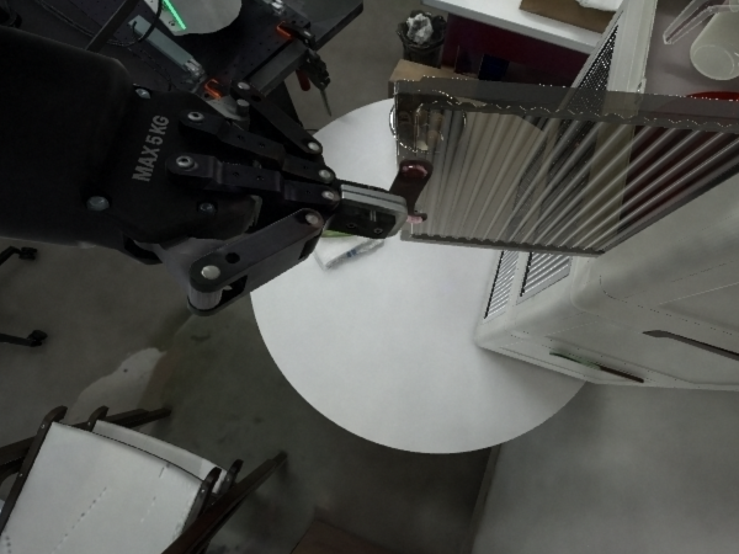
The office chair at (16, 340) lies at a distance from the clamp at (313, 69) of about 159 centimetres.
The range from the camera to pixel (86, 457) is 108 centimetres.
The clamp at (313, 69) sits 90 centimetres from the camera.
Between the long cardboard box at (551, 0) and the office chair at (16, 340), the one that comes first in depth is the long cardboard box.
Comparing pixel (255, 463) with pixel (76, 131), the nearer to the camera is pixel (76, 131).
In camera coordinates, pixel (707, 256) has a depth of 21 centimetres.
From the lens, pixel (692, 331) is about 33 centimetres away.
